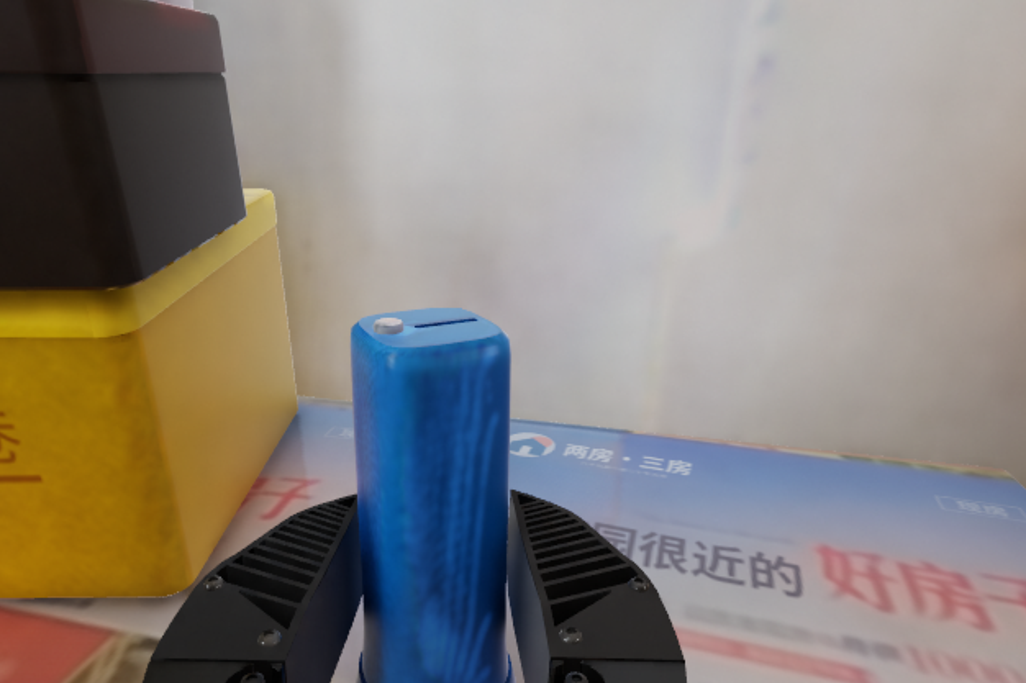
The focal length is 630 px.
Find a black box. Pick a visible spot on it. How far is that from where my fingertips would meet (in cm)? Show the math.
Where the fingertips would meet: at (437, 535), depth: about 16.6 cm
Black box: at (56, 164), depth: about 16.4 cm
Forward = object depth - fingertip depth = 16.4 - 16.6 = -0.2 cm
Right of the fingertips: about -9.9 cm
Down from the fingertips: about -9.7 cm
Straight-line distance = sqrt(forward^2 + right^2 + down^2) = sqrt((-0.2)^2 + (-9.9)^2 + (-9.7)^2) = 13.9 cm
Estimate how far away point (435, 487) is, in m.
0.12
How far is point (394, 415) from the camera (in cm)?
11.8
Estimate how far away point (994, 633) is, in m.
0.22
